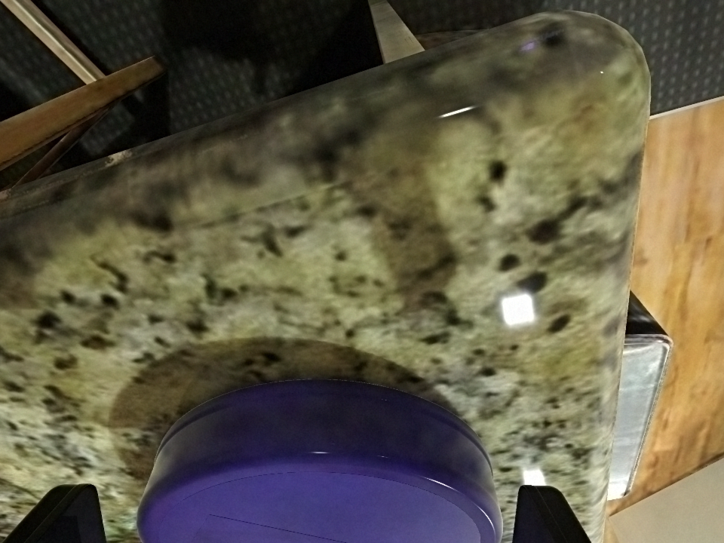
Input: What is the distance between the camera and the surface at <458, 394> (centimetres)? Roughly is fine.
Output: 12
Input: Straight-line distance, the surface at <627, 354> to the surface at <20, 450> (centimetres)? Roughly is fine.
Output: 64
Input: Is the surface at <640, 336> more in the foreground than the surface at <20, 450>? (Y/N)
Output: N
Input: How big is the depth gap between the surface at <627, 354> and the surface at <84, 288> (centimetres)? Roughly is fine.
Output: 47
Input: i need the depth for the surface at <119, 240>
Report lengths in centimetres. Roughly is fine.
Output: 9
